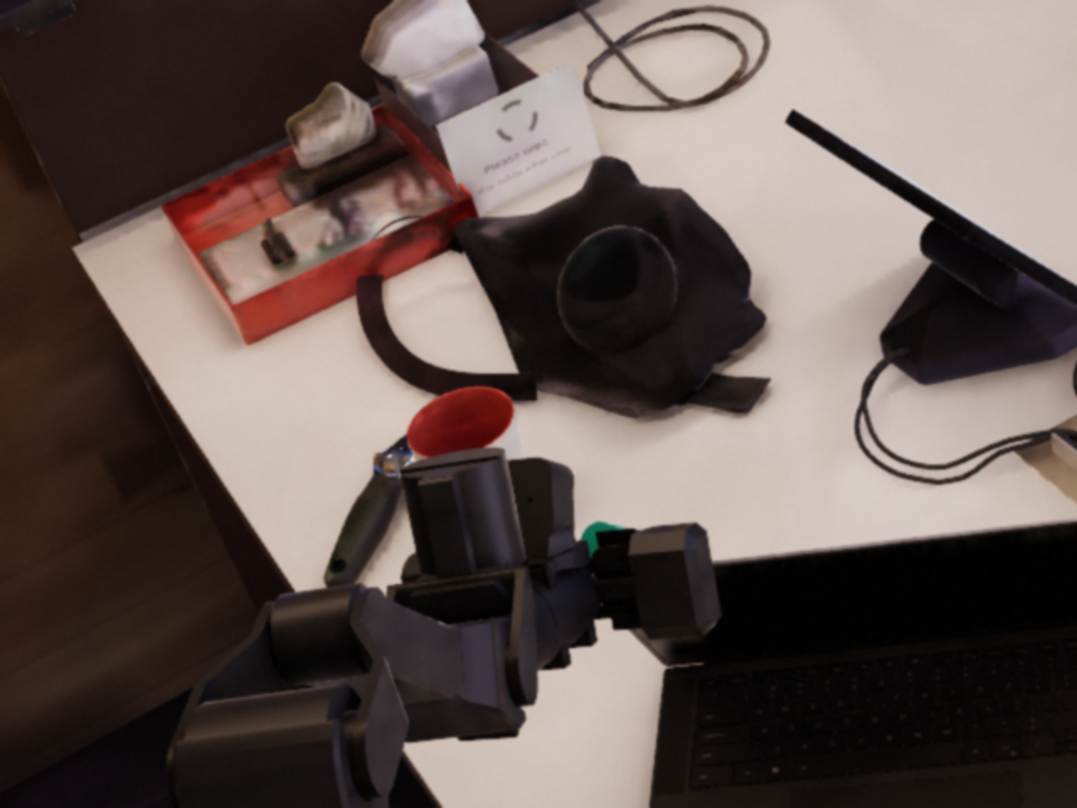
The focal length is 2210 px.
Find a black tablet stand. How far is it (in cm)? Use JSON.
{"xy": [963, 305], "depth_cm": 177.5}
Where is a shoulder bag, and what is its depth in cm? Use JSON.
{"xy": [593, 271], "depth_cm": 183.6}
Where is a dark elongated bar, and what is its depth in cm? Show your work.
Location: (302, 189)
Edge pixels: (283, 192), (399, 139)
Size in pixels = sqrt((399 - 283)^2 + (192 - 139)^2) = 128 px
Real size: about 12.9 cm
Distance = focal length * real size / size in pixels = 2210 * 12.9 / 128 = 222.7 cm
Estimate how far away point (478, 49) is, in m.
2.284
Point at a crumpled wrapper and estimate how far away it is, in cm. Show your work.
Location: (355, 125)
Edge pixels: (289, 139), (367, 104)
Size in pixels = sqrt((367 - 289)^2 + (139 - 104)^2) = 85 px
Real size: about 8.6 cm
Distance = focal length * real size / size in pixels = 2210 * 8.6 / 85 = 223.6 cm
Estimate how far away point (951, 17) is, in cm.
222.5
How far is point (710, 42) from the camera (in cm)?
230.4
